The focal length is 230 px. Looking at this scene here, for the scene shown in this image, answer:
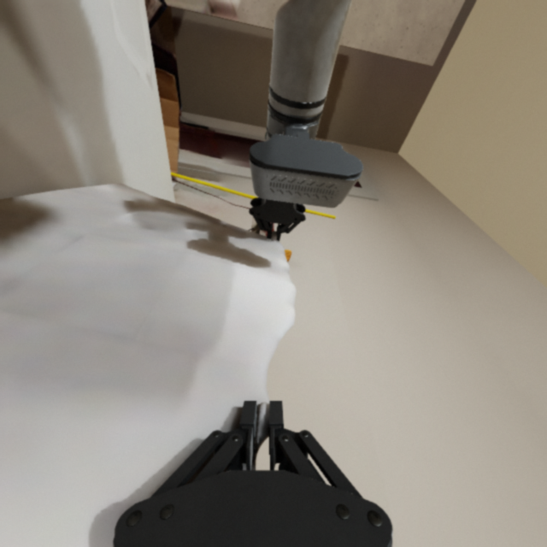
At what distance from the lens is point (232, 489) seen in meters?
0.09

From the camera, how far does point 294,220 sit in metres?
0.37

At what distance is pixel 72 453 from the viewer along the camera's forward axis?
0.11 meters

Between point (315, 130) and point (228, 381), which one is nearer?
point (228, 381)

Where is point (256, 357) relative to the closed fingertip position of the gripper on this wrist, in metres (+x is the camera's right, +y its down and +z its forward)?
(-0.008, -0.018, 0.045)

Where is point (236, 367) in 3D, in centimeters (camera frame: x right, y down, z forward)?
(-2.9, 7.3, 17.7)

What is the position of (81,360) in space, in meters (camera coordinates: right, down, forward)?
(-0.125, 0.057, 0.148)

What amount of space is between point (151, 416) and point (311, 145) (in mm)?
237

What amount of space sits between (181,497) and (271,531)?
3.4cm

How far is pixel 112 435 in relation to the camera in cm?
12.2

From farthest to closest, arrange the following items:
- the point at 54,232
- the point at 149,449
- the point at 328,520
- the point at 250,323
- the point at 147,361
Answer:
the point at 54,232 → the point at 250,323 → the point at 147,361 → the point at 149,449 → the point at 328,520

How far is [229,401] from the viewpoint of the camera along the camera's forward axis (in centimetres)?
15.2

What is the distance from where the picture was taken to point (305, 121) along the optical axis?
0.23 metres

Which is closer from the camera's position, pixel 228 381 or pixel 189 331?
pixel 228 381

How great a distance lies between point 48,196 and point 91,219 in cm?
7.7

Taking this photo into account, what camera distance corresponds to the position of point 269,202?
0.34 m

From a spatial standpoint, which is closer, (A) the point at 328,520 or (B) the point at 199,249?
(A) the point at 328,520

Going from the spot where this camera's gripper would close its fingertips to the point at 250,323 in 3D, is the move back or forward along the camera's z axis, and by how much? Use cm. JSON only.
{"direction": "forward", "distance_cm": 6.8}

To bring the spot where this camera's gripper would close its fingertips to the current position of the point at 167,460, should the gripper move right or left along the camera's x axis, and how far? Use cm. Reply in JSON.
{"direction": "left", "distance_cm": 5.0}

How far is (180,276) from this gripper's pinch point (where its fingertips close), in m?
0.15

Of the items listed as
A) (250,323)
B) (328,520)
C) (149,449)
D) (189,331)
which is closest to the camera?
(328,520)

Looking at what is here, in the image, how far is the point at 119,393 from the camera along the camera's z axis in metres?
0.14

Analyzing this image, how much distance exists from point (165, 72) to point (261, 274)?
172.2 cm

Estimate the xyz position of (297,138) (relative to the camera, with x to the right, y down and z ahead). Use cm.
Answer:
(2.2, -12.3, 20.8)

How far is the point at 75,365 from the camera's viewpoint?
0.14m

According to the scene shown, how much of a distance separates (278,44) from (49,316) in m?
0.28
